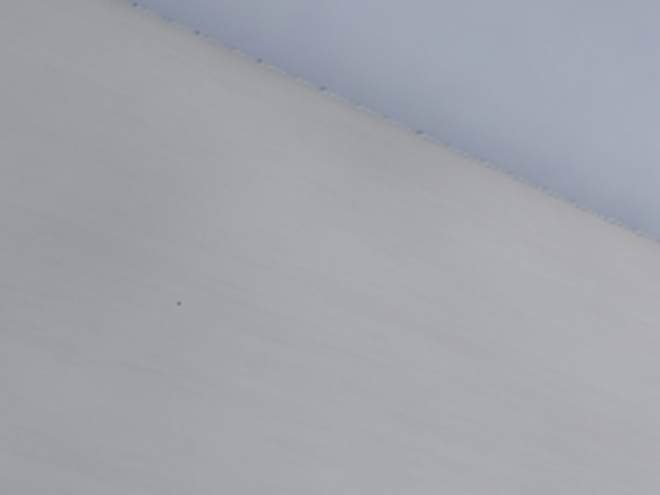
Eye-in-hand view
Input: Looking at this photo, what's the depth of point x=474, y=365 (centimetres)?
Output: 53.3
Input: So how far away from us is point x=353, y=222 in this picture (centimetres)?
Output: 54.3
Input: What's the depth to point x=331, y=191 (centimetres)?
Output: 54.7
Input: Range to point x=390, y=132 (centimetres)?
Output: 60.2
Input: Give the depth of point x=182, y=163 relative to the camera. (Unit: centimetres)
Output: 50.1
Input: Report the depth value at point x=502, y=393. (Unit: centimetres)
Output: 53.3
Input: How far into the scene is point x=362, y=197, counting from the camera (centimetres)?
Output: 55.8
